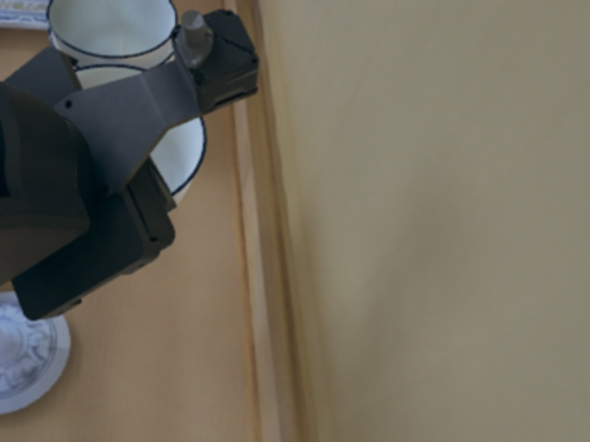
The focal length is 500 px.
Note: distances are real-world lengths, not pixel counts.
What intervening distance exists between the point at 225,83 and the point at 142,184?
6.6 cm

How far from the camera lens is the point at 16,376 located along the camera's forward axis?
0.33 m

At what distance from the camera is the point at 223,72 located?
0.571 ft

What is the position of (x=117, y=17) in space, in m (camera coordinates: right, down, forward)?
(-0.181, -0.206, 0.499)

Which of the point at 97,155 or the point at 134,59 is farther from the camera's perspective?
the point at 134,59

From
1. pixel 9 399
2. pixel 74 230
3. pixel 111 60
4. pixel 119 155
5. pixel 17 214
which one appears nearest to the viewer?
pixel 17 214

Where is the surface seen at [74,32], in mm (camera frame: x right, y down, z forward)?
(-216, -183, 478)

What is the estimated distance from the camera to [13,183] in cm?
15.0

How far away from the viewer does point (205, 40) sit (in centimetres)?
17.2

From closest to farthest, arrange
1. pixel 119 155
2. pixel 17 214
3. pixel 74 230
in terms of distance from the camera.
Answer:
pixel 17 214 < pixel 74 230 < pixel 119 155

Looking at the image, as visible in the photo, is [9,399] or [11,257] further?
[9,399]

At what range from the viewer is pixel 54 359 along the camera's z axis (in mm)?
347

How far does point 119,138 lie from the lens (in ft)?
0.63

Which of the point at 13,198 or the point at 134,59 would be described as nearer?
the point at 13,198

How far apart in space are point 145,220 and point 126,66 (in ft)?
0.57

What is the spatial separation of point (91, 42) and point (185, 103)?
36.7cm

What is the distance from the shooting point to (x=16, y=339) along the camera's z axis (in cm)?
33.8

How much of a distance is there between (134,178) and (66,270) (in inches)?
1.87

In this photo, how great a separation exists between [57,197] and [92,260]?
4.1 cm

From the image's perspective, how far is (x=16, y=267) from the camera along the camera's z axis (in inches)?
6.87

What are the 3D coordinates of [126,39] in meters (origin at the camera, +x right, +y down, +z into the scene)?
(-0.173, -0.186, 0.505)

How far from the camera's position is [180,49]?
17.2 centimetres

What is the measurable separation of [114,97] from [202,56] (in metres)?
0.05
